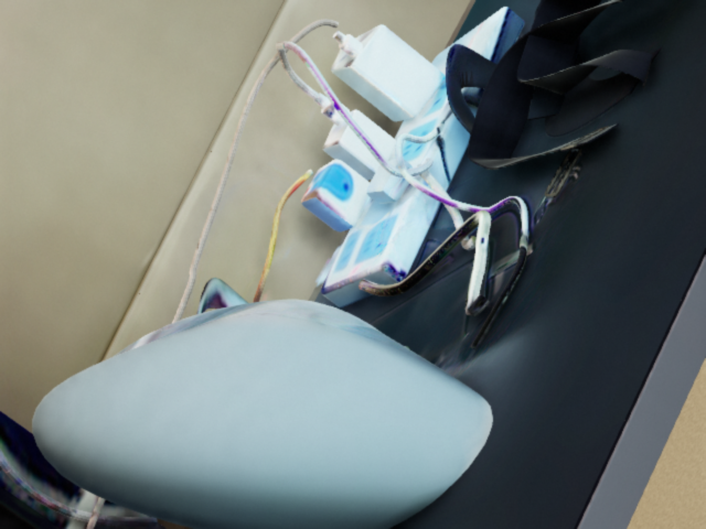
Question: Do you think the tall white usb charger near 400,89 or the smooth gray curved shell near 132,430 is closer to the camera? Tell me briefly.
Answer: Pretty sure it's the smooth gray curved shell.

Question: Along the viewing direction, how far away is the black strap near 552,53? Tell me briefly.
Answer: Maybe 1.85 m.

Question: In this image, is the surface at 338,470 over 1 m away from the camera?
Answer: yes

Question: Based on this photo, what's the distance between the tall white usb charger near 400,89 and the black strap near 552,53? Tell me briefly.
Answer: The distance is about 0.14 m.

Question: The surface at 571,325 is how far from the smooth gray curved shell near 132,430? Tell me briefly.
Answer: Approximately 0.27 m.

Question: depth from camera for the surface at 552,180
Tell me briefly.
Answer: Close to 1.78 m.

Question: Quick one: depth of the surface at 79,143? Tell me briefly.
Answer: I'd estimate 1.89 m.

